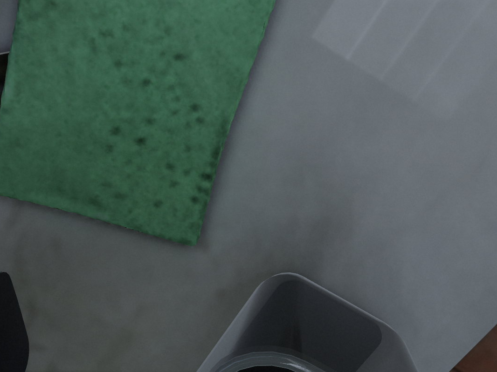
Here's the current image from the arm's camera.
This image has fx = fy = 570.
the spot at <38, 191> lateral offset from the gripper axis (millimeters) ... left by 65
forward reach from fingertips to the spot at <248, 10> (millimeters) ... 77
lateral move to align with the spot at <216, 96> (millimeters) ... left by 9
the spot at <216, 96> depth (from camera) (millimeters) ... 166
